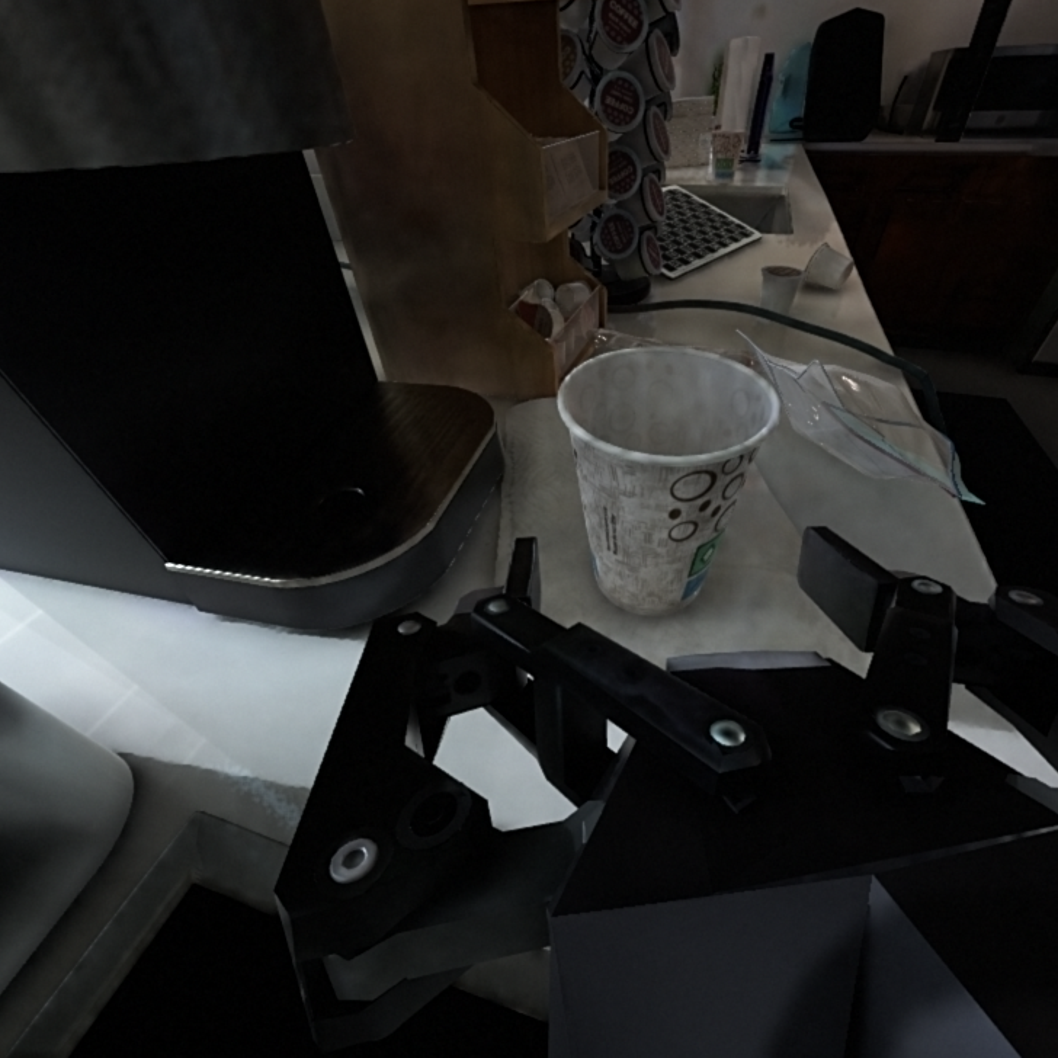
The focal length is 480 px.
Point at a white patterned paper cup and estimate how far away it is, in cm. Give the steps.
Position in the image: (692, 438)
Opposite edges: (592, 566), (695, 350)
Apparent span = √((695 - 592)² + (566 - 350)²) = 239 px
True span ≈ 11.5 cm
Distance = focal length × true span / apparent span = 480 × 11.5 / 239 = 23.1 cm
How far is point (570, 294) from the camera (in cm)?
49.2
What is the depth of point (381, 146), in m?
0.33
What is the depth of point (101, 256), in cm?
19.7
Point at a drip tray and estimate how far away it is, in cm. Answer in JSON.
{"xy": [260, 603], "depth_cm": 24.1}
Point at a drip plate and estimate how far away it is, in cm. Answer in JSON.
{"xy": [371, 491], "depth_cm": 27.9}
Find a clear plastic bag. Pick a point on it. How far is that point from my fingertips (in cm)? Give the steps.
Where the fingertips would meet: pixel (664, 543), depth ≈ 16.9 cm
Clear plastic bag: pixel (856, 439), depth ≈ 26.6 cm
Ahead = object depth - fingertip depth = 26.6 - 16.9 = 9.7 cm
Right of the fingertips ≈ 12.4 cm
Down from the fingertips ≈ -4.8 cm
Distance = √(ahead² + right² + down²) = √(9.7² + 12.4² + (-4.8)²) = 16.5 cm
